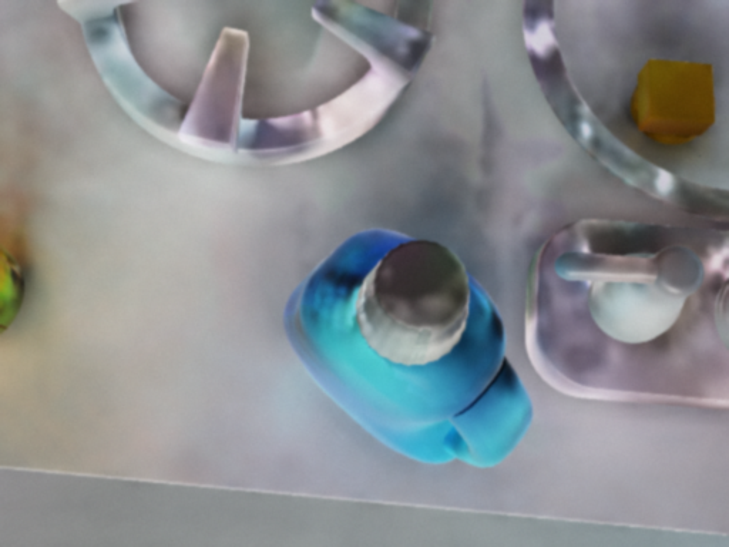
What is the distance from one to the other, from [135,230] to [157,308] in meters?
0.030

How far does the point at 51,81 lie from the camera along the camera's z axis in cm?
30.4

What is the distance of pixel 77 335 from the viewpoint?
28.1cm

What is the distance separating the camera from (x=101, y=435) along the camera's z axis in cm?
27.2

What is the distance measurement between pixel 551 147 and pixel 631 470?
12.0 cm

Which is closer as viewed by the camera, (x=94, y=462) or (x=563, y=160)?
(x=94, y=462)

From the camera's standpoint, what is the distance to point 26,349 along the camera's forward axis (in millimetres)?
279

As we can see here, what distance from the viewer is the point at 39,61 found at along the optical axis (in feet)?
1.004

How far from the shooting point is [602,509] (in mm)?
273

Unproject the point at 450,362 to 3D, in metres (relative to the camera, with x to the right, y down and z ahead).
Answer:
(0.019, 0.020, 0.180)

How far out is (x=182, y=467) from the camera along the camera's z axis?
27.1 cm

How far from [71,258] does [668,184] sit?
21.8 cm

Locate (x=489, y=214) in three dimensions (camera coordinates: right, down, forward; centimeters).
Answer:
(4.6, -2.2, 29.8)

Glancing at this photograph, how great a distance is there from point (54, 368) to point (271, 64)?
136 millimetres

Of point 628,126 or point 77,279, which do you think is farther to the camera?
point 628,126

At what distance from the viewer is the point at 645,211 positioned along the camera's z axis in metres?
0.300

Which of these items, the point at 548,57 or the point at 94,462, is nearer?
the point at 94,462
